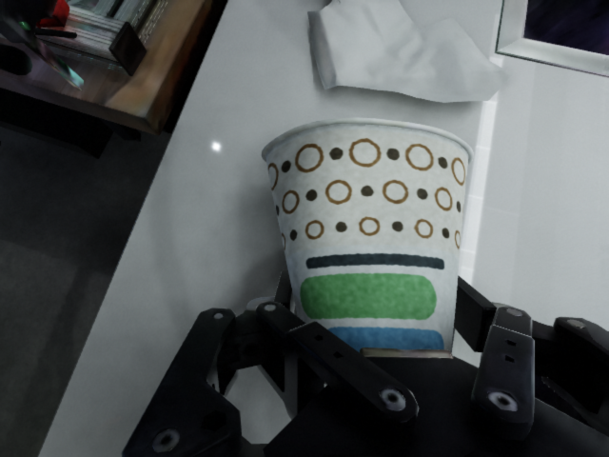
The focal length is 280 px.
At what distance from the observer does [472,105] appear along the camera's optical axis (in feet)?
0.636

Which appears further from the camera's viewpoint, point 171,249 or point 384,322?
point 171,249

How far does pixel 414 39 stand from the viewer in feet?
0.663

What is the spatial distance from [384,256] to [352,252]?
13 mm

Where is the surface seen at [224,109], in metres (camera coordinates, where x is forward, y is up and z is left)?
(0.195, 0.082, 0.056)

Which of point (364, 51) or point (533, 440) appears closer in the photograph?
point (533, 440)

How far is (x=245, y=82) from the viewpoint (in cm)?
20.0

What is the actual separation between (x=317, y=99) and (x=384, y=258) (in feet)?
0.433

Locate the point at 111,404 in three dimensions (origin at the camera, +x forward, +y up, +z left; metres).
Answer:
(0.154, -0.096, 0.105)

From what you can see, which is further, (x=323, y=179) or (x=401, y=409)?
(x=323, y=179)

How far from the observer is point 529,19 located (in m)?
0.472

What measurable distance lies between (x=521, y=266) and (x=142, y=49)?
1.369 ft

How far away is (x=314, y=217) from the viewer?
0.408ft

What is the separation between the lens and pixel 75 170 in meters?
1.123

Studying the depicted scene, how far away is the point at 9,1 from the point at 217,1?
0.220 metres

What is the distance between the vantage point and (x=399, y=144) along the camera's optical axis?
0.131 metres

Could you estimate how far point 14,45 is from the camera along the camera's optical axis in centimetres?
33.3
